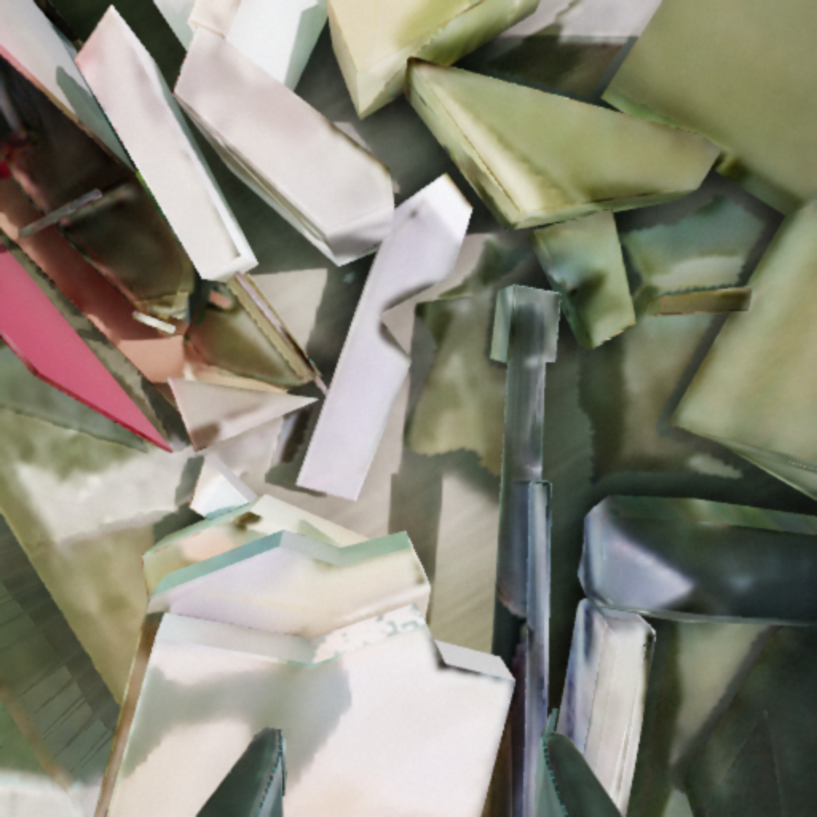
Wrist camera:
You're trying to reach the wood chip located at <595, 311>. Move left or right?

right

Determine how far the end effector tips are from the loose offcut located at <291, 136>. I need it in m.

0.120

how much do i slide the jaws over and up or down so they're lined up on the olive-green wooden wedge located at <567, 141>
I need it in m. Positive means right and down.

(0.037, -0.086)

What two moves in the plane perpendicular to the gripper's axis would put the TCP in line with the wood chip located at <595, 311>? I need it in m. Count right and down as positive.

(0.049, -0.040)

